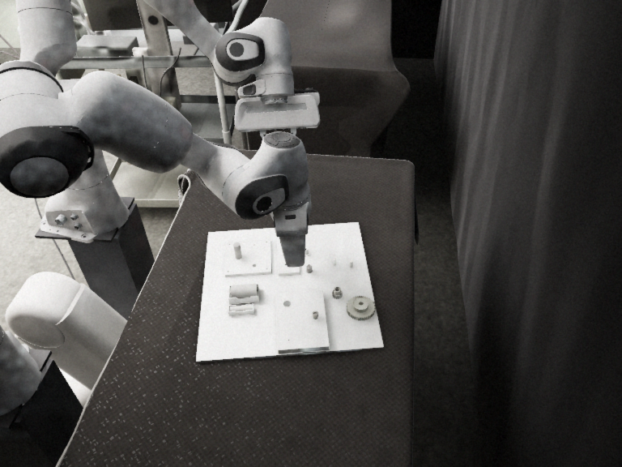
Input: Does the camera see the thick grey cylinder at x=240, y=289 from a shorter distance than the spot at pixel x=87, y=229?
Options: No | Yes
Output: Yes
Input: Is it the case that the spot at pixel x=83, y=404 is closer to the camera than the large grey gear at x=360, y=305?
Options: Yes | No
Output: No
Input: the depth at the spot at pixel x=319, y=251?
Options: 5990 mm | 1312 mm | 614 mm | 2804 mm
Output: 1312 mm
